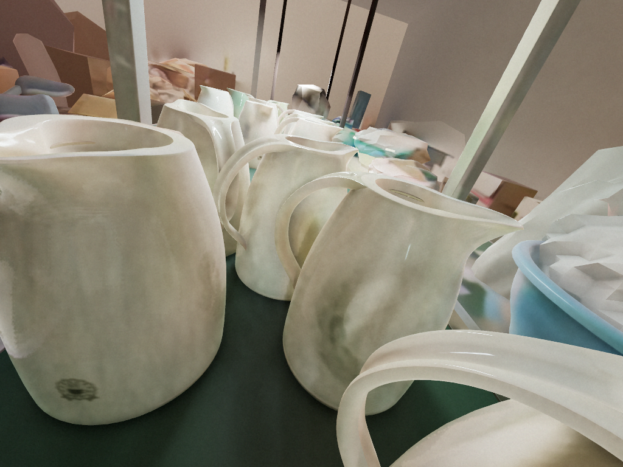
Report the depth value at the open white pitcher located at <376, 299>. Report lengths in meters. -> 0.17m
Report the depth value at the spot at pixel <332, 242>. Report lengths in meters. -> 0.19m
Report the depth value at the spot at pixel <198, 273>. Report lengths in meters. -> 0.17m
Report the depth value at the spot at pixel <354, 360>. Report lengths in meters. -> 0.19m
Report the depth value at the spot at pixel <47, 376>. Report lengths in meters. -> 0.15m
